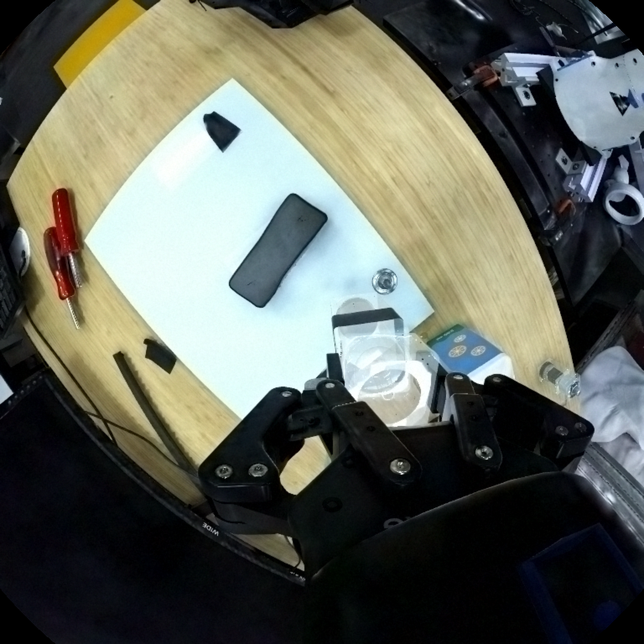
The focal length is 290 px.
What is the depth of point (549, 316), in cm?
36.3
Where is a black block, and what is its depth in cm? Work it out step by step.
Position in the image: (293, 242)
Edges: (245, 299), (310, 203)
Size in the image = √((310 - 245)² + (299 - 203)²) = 116 px
Real size ≈ 12.4 cm
Distance from the camera = focal length × real size / size in the image = 290 × 12.4 / 116 = 31.0 cm
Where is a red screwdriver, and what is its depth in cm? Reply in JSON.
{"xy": [63, 213], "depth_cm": 26.8}
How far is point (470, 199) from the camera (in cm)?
31.3
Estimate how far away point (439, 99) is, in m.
0.273
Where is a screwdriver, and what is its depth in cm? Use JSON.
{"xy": [59, 260], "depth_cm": 28.6}
